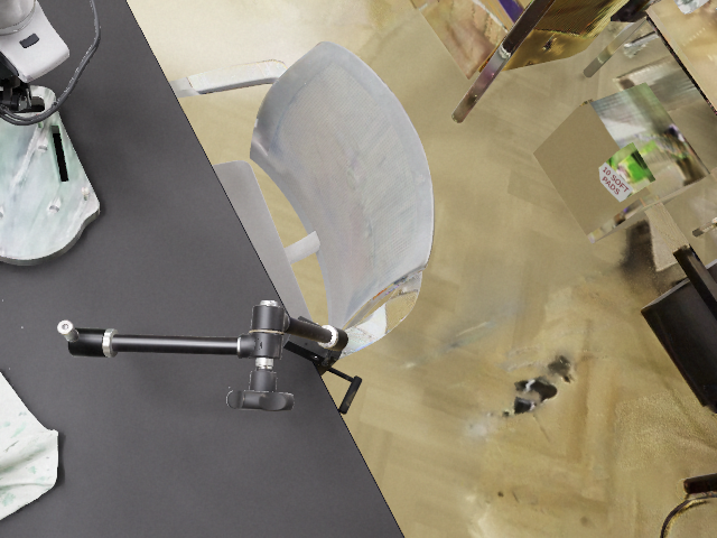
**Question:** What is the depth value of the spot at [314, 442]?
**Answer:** about 93.1 cm

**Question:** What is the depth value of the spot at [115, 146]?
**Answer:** about 101.5 cm

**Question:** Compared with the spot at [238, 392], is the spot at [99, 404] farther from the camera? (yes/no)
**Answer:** yes

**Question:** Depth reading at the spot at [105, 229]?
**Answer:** about 95.8 cm

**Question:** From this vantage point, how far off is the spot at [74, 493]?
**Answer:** about 81.3 cm

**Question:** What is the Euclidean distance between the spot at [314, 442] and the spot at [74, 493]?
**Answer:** about 31.2 cm

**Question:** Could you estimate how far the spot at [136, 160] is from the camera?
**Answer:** about 101.6 cm

